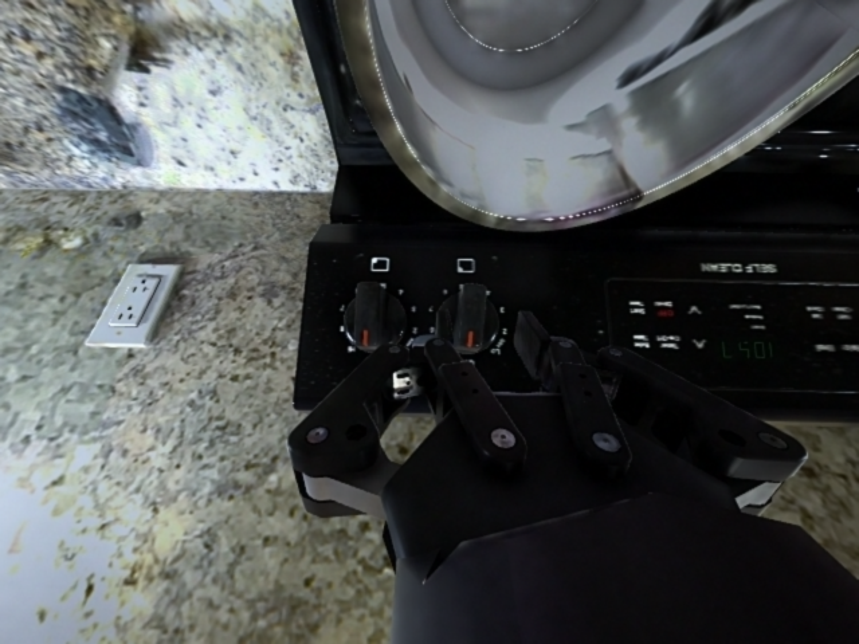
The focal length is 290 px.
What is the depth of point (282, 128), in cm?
36.2
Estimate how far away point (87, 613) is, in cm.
24.0
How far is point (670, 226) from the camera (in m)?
0.304
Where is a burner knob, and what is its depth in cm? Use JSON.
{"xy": [379, 310], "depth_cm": 20.3}
